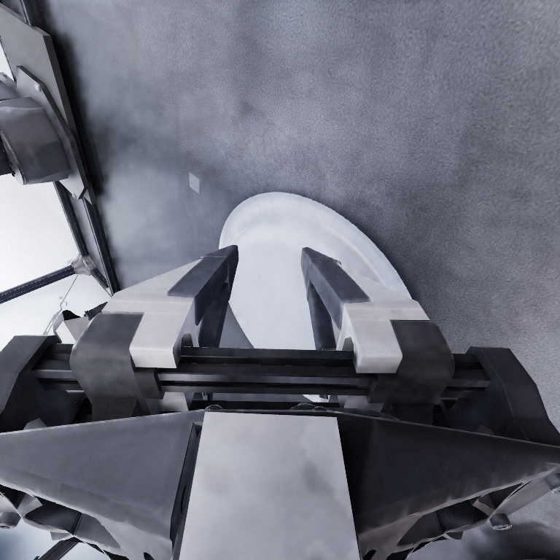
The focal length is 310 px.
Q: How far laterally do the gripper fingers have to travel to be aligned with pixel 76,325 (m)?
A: 0.237 meters to the left
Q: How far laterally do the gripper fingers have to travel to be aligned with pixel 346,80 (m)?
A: 0.048 meters to the right
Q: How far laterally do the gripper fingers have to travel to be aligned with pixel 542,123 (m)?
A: 0.127 meters to the right
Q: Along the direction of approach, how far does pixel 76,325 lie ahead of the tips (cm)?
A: 11.7 centimeters
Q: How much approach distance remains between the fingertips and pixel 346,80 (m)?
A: 0.089 meters
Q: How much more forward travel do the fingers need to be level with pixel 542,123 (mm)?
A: 16 millimeters
